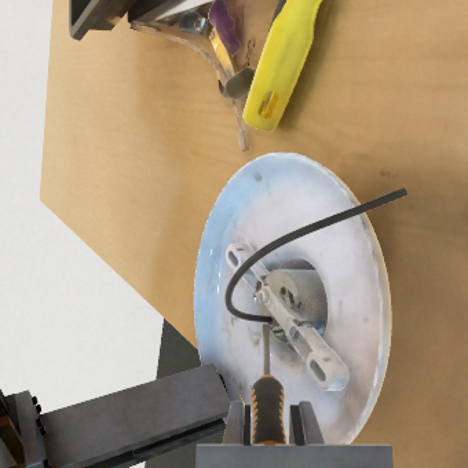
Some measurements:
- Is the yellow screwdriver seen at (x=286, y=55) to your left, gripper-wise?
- no
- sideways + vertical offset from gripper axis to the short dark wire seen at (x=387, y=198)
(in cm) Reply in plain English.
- To center the short dark wire seen at (x=387, y=198) on the tool axis, the gripper moves 4.2 centimetres to the right and 8.0 centimetres up.
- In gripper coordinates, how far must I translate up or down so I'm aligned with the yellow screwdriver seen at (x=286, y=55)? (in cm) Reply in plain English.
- The up/down offset of the yellow screwdriver seen at (x=286, y=55) from the tool axis, in the gripper's own frame, is 14.6 centimetres up.
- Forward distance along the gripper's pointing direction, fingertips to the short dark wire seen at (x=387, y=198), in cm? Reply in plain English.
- For the fingertips to be even with the short dark wire seen at (x=387, y=198), the arm must advance 2.7 centimetres.
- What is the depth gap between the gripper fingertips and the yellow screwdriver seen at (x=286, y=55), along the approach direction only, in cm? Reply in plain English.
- The remaining forward travel before the fingers are even with the yellow screwdriver seen at (x=286, y=55) is 14.7 centimetres.
